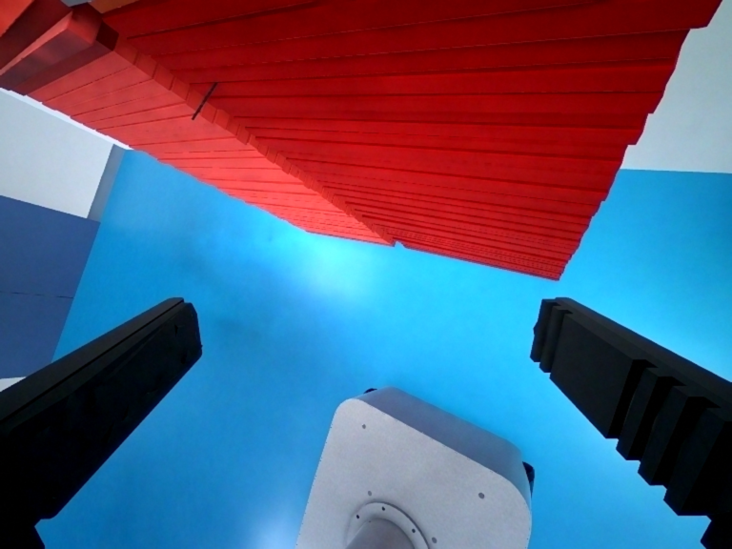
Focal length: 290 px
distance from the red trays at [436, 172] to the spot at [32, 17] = 570 millimetres
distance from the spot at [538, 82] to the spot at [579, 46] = 35 millimetres
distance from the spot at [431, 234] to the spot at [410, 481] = 674 millimetres
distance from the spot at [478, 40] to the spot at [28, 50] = 666 millimetres
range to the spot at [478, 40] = 218 millimetres
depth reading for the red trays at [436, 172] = 455 millimetres
